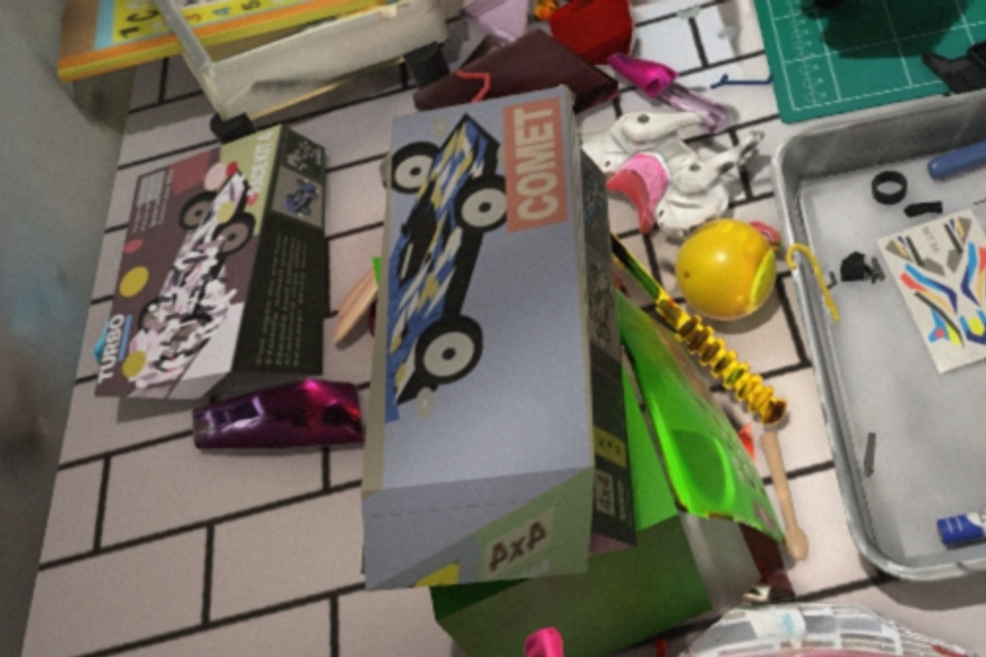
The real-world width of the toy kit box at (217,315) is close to 14.7 cm.
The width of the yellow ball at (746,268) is 6.0 cm.
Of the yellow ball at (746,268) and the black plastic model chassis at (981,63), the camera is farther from the black plastic model chassis.
